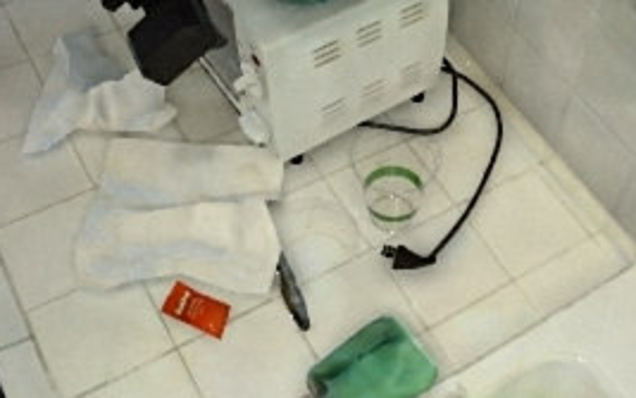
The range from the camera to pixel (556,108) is 33.3 in.
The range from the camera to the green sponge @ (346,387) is 29.0 in.
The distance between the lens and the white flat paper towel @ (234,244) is 33.1 in.
